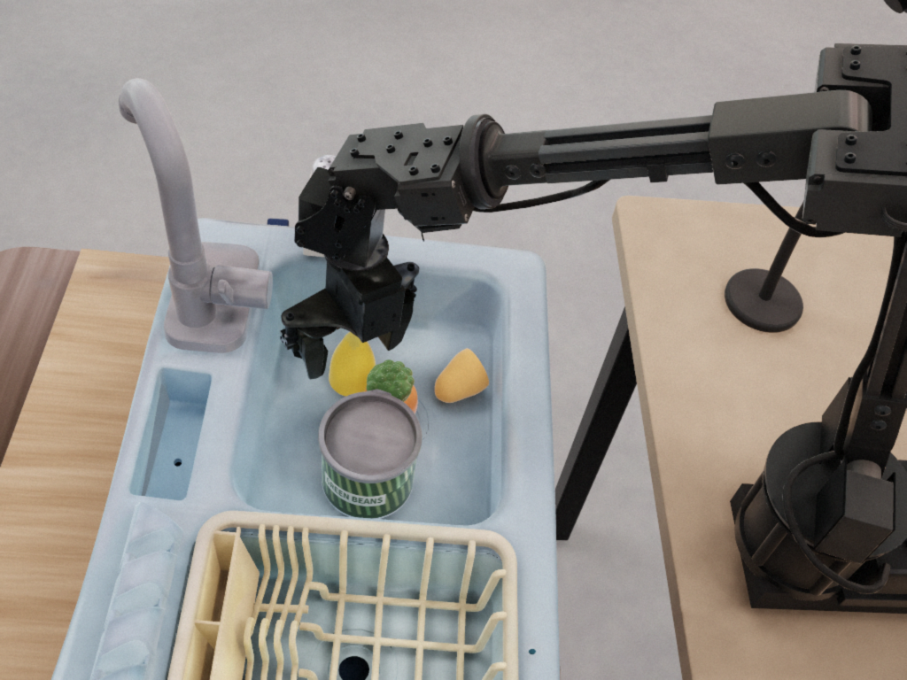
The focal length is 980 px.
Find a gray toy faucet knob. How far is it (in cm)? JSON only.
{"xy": [222, 284], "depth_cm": 58.6}
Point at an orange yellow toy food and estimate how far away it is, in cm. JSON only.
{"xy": [463, 369], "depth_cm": 68.6}
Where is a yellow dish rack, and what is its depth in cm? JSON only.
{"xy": [229, 602], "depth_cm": 53.9}
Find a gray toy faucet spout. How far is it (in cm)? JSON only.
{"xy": [173, 159], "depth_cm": 54.0}
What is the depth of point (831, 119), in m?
0.431
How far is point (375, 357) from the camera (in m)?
0.722
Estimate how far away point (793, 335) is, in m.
0.880
